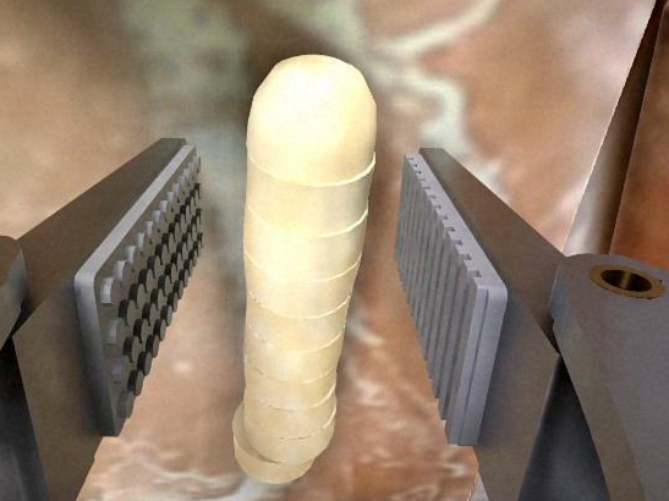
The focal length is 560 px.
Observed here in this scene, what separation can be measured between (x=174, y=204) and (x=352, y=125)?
1.31 inches

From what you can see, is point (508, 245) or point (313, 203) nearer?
point (508, 245)

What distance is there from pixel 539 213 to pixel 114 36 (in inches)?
3.99

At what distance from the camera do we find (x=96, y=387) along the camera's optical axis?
0.061m

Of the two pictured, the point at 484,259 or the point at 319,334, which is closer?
the point at 484,259

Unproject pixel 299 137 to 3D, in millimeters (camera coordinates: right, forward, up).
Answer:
(-6, 94, 19)

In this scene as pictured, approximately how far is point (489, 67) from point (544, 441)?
0.274ft

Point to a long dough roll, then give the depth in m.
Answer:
(259, 442), 0.149 m

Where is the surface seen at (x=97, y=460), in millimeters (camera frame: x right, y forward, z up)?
(-80, 184, -70)

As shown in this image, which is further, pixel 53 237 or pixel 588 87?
pixel 588 87

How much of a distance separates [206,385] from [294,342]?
5.4 centimetres

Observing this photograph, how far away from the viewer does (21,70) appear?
0.105 meters

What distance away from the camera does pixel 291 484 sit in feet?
0.661

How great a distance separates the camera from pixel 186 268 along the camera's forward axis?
0.097 metres

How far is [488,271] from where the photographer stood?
6.1 centimetres

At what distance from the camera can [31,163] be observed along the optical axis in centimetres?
11.7

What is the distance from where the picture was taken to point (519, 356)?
0.054 metres

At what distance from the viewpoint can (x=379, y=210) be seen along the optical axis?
0.431 ft
